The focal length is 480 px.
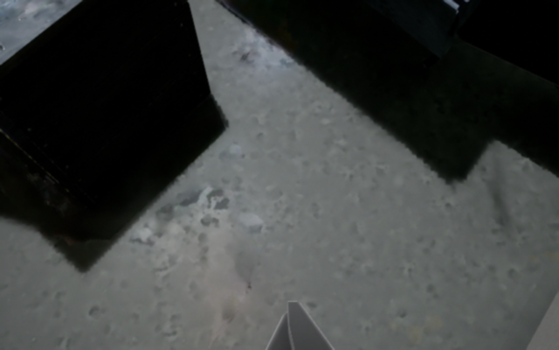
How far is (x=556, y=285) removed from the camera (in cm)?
71.1

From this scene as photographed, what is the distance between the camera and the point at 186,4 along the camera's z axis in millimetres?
652

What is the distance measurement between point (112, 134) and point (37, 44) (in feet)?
0.696

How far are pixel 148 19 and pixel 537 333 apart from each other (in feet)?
2.125

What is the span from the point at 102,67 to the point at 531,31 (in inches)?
21.47

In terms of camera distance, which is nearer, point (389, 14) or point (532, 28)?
point (532, 28)

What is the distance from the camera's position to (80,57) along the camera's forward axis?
0.556m

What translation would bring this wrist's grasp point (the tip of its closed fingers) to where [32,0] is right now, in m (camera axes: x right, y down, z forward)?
(-0.267, -0.225, 0.387)

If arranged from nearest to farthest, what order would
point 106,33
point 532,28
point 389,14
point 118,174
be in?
1. point 106,33
2. point 532,28
3. point 389,14
4. point 118,174

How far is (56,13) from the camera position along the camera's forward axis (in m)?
0.500

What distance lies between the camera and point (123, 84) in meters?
0.647

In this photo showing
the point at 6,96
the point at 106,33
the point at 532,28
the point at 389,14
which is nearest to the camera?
the point at 6,96

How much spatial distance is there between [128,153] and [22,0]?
0.295m

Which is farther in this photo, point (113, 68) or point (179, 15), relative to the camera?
point (179, 15)

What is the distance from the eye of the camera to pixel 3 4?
506mm

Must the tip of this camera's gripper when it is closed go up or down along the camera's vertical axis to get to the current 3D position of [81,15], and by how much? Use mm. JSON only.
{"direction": "up", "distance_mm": 213}

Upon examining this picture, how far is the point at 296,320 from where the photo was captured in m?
0.102

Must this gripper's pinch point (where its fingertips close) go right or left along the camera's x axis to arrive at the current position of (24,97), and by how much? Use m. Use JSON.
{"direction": "left", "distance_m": 0.285}

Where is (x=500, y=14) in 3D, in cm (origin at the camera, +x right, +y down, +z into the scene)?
(28.7, -20.8, 61.9)

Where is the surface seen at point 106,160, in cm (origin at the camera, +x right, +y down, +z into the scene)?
(-26.2, -2.2, 72.1)

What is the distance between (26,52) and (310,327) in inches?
19.68

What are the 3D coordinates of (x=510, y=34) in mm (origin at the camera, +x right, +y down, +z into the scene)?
(306, -186, 631)

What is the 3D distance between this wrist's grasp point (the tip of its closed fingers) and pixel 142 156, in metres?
0.717

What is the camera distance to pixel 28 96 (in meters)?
0.528

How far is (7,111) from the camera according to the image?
1.697ft

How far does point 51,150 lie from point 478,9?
59.0cm

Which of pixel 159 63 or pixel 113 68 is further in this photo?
pixel 159 63
